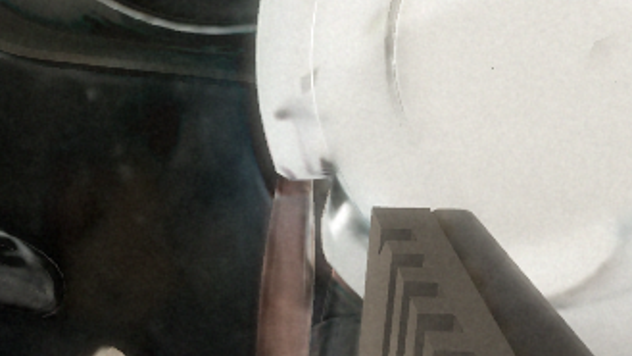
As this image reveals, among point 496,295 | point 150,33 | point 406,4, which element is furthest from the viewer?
point 150,33

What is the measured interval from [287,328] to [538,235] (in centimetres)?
10.7

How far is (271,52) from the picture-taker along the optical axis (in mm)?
343

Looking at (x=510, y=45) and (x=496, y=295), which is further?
(x=510, y=45)

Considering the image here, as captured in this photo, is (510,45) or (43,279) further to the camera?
(43,279)

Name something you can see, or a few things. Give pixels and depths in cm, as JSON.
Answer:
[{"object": "brown utensil handle", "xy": [285, 233], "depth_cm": 40.2}]

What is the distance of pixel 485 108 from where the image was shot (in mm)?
376

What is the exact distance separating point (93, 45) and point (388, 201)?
202mm

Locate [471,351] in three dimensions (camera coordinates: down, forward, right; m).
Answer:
(0.009, 0.050, 0.008)

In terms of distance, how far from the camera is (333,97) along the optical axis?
1.171 ft

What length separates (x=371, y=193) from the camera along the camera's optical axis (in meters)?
0.367

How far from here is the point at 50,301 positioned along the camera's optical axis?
41.3cm

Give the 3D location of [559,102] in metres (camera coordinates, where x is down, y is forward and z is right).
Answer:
(-0.028, 0.376, 0.090)

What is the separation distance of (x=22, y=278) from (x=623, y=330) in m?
0.239

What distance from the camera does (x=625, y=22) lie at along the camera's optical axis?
1.205 feet

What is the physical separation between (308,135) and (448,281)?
29.8cm

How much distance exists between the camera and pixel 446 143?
0.380 meters

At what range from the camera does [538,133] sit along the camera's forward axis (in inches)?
14.91
